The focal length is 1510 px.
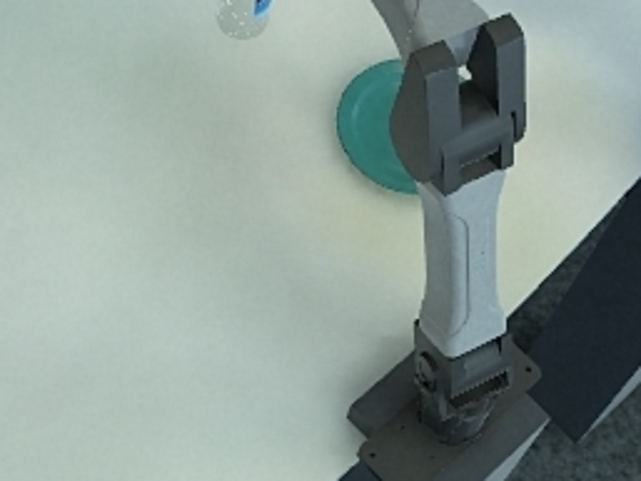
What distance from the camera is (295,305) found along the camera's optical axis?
60.22 inches

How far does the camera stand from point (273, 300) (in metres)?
1.529

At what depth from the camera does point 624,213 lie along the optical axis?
1.823m

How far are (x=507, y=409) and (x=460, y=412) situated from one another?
0.095m

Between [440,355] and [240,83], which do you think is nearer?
[440,355]

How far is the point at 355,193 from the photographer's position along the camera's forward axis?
1.597 metres

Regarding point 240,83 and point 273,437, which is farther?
point 240,83

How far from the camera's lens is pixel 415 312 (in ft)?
5.059

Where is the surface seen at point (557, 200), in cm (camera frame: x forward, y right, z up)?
(162.3, 25.6, 4.3)

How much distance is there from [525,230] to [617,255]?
0.331m

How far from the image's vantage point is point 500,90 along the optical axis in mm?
1152

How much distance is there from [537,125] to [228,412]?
0.483 metres

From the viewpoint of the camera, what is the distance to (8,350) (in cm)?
147.1

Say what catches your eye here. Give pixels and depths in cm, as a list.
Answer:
- clear bottle [233, 8]: 161.4 cm

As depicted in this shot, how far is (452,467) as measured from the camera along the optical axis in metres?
1.434

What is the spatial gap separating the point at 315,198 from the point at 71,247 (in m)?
0.260

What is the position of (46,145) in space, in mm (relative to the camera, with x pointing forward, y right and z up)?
(1578, -286, 99)
